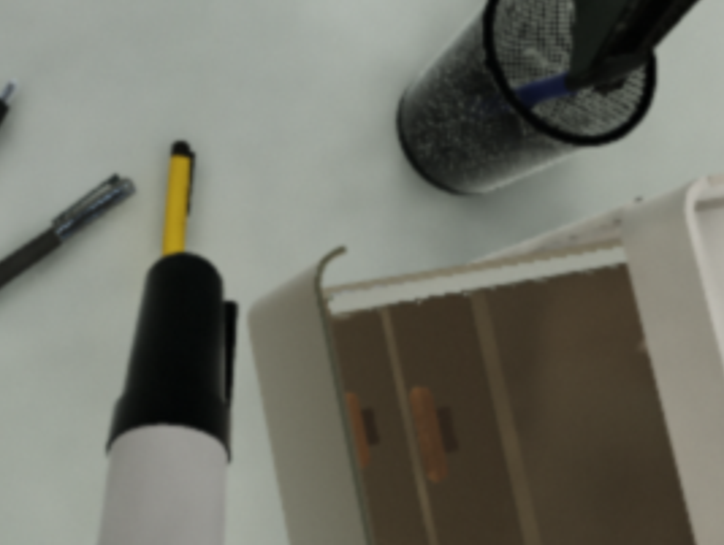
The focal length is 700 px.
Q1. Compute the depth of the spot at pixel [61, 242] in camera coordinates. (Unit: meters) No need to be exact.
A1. The distance between the lens and the spot at pixel [61, 242] is 0.31 meters.

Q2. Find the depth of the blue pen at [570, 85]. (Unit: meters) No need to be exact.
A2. The camera is separated from the blue pen at [570, 85] by 0.32 meters.

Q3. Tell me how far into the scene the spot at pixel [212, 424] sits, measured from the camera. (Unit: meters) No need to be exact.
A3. From where the picture was taken, the spot at pixel [212, 424] is about 0.09 meters away.

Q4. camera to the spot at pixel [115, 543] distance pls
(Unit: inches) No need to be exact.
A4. Measured from the camera, the spot at pixel [115, 543] is 3 inches away.

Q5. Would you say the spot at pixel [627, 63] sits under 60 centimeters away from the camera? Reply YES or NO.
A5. YES

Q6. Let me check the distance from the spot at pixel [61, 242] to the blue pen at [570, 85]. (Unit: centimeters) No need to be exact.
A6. The actual distance between the spot at pixel [61, 242] and the blue pen at [570, 85] is close to 24 centimeters.

